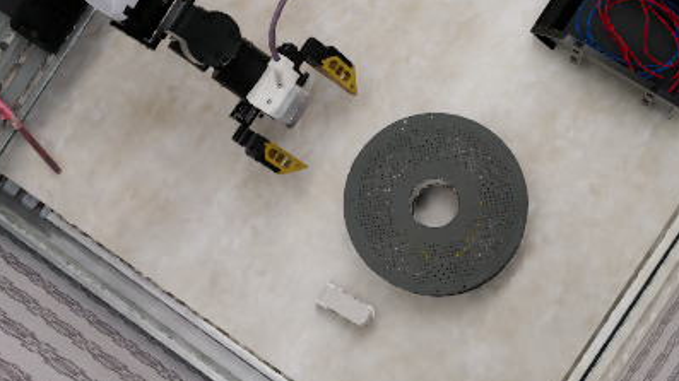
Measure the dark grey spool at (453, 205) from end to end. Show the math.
Real size ≈ 19.8 cm
Edges: (343, 205), (528, 205)
Size in the image = 528 - 343 = 185 px
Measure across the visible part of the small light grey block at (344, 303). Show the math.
Real size ≈ 6.4 cm
Edges: (323, 292), (372, 319)
Size in the image = √((372 - 323)² + (319 - 292)²) = 56 px
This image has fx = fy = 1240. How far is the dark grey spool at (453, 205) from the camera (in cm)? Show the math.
Depth = focal length × real size / size in the image = 1240 × 19.8 / 185 = 132.7 cm
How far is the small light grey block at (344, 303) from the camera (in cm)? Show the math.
Depth = focal length × real size / size in the image = 1240 × 6.4 / 56 = 141.7 cm
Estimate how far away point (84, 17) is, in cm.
152.4
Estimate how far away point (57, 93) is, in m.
1.52
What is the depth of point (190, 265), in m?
1.46
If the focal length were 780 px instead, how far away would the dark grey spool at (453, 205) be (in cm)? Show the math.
Depth = focal length × real size / size in the image = 780 × 19.8 / 185 = 83.5 cm
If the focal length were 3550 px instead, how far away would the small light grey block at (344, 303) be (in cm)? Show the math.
Depth = focal length × real size / size in the image = 3550 × 6.4 / 56 = 405.7 cm
